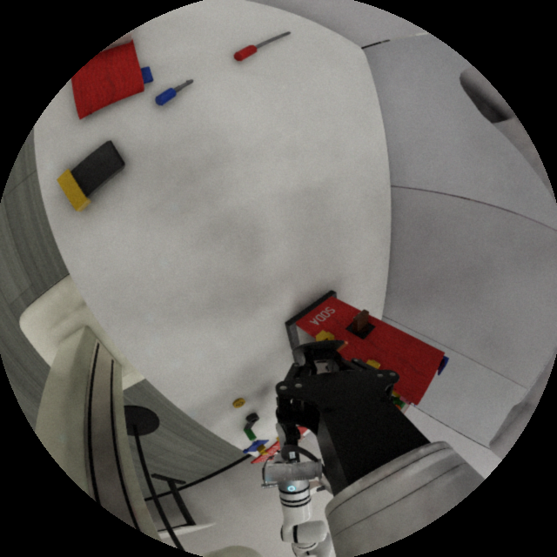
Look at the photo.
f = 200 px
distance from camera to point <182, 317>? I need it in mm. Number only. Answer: 207
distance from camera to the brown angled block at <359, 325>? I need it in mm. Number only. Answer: 251
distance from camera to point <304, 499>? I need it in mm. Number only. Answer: 191
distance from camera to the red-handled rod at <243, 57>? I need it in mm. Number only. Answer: 121
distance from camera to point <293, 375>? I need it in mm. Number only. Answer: 137
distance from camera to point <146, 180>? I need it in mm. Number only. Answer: 141
